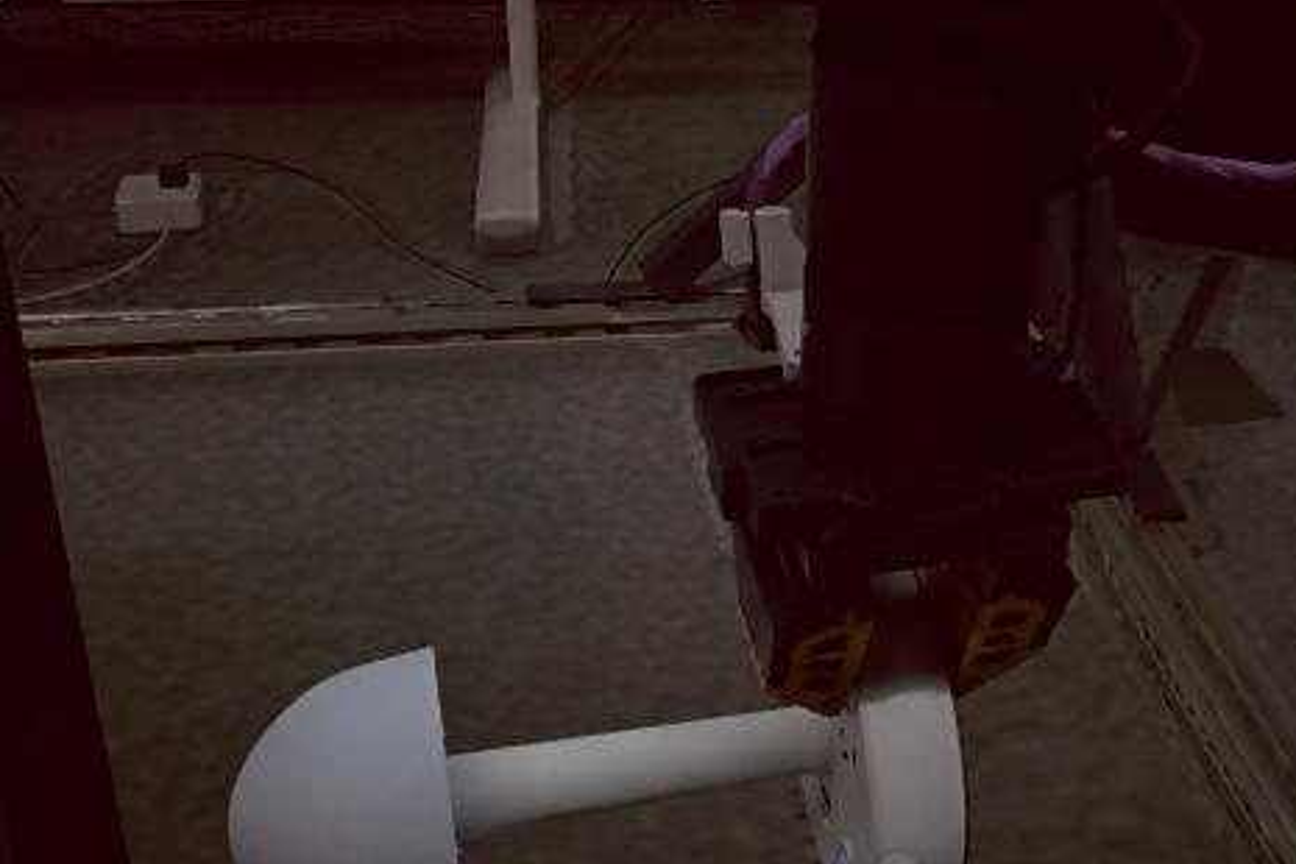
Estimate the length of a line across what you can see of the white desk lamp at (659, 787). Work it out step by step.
Real span ≈ 20.1 cm
Edge pixels: (234, 857), (963, 738)
Span in the image = √((963 - 234)² + (857 - 738)²) = 739 px
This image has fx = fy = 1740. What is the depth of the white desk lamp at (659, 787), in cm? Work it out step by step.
Distance = focal length × real span / span in the image = 1740 × 20.1 / 739 = 47.3 cm
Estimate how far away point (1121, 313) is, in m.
1.150
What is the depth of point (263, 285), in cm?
144.8
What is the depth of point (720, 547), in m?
1.109
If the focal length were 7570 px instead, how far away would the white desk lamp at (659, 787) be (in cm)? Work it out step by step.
Distance = focal length × real span / span in the image = 7570 × 20.1 / 739 = 205.9 cm
